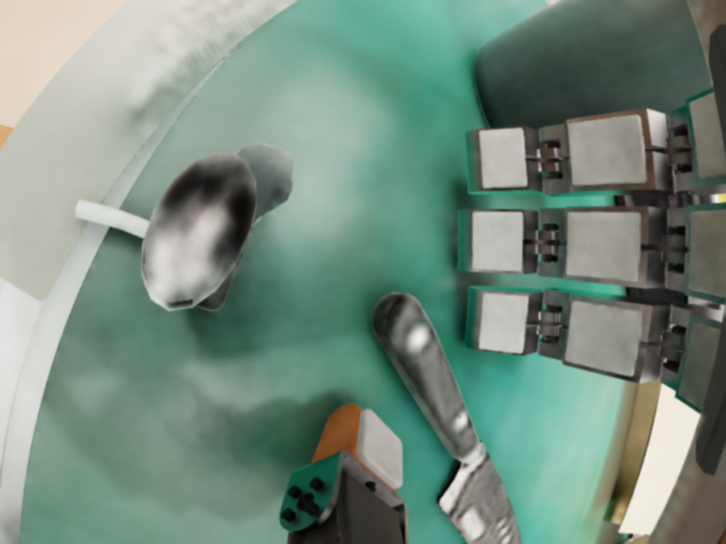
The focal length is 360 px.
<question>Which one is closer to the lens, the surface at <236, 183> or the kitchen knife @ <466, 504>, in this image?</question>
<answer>The surface at <236, 183> is in front.</answer>
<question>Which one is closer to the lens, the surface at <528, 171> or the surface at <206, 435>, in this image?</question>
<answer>The surface at <206, 435> is in front.</answer>
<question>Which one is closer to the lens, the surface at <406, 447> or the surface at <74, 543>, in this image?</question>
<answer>The surface at <74, 543> is in front.</answer>
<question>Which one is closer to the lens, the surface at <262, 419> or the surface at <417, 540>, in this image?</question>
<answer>The surface at <262, 419> is in front.</answer>
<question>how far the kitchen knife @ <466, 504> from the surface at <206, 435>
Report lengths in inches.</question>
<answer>Close to 5.7in.</answer>
